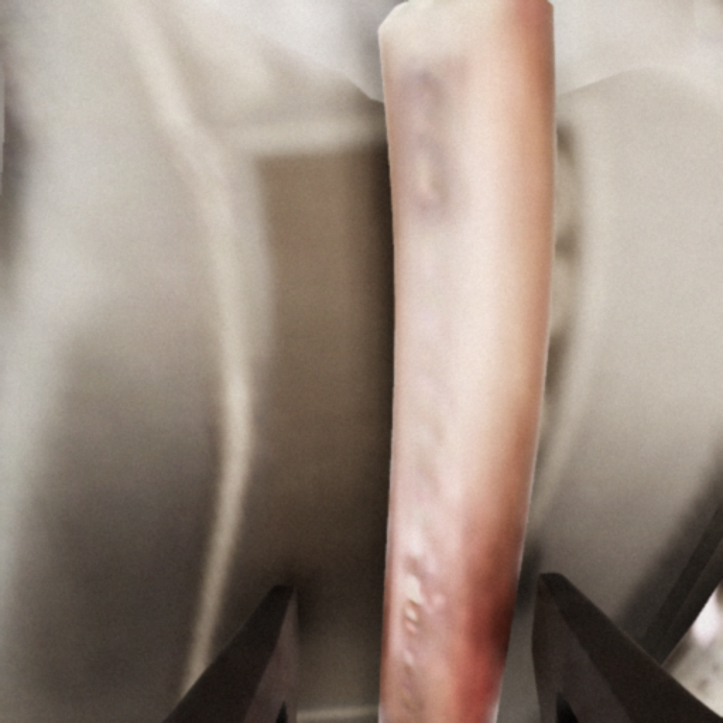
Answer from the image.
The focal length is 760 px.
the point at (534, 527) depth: 104 millimetres
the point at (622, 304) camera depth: 89 millimetres
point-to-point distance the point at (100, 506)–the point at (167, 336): 27 millimetres
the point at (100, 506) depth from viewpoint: 102 millimetres
